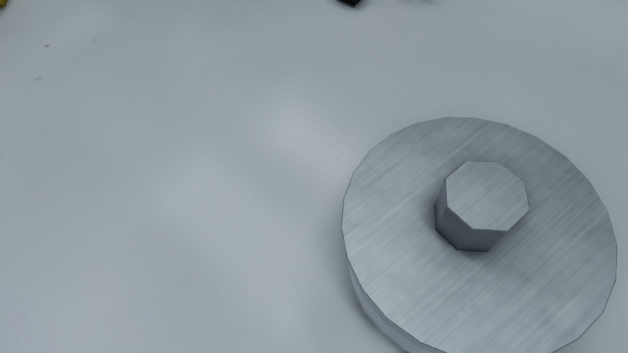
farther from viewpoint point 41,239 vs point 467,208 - point 41,239
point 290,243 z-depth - 0.182 meters
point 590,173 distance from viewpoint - 0.177 meters
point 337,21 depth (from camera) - 0.256 meters
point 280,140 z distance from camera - 0.213 meters
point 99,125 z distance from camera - 0.240 meters
